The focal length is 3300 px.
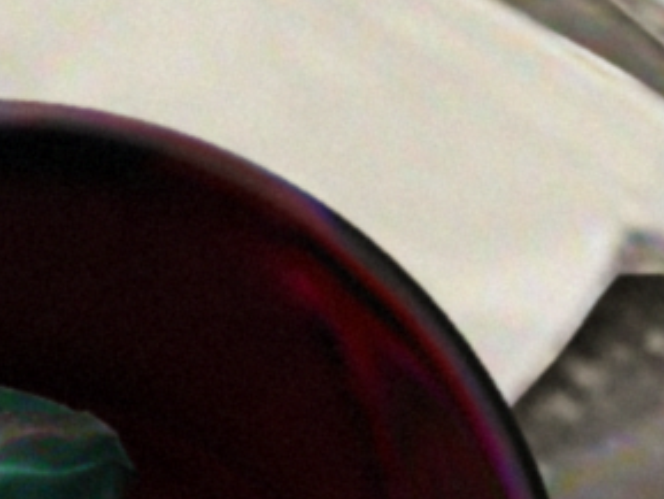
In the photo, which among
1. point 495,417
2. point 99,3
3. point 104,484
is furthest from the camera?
point 99,3

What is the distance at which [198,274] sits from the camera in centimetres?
31.6

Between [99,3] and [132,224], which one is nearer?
[132,224]

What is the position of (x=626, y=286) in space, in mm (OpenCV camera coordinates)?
(34, 4, 387)

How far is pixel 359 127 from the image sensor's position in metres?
0.378

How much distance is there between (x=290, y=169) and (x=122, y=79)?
0.022m

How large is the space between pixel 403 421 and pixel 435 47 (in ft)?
0.258

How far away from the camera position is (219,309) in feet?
1.050

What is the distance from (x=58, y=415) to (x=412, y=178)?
2.40 inches

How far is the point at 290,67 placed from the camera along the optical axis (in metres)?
0.379

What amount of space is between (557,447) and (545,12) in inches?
2.13

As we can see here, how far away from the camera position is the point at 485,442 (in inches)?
11.57

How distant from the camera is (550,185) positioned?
37.5 centimetres

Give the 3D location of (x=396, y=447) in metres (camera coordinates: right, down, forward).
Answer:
(0.006, 0.019, 0.313)

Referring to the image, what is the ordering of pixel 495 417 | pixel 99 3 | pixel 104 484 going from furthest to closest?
pixel 99 3 → pixel 104 484 → pixel 495 417

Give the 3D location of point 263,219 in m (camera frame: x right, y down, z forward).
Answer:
(-0.006, -0.003, 0.301)

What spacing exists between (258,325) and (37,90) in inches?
2.84

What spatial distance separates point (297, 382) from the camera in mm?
322

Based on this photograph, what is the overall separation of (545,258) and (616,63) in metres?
0.033

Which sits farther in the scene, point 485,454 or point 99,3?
point 99,3

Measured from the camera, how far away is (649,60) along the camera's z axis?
15.61 inches

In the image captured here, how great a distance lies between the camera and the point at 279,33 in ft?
1.243

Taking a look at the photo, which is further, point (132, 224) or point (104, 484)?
point (104, 484)
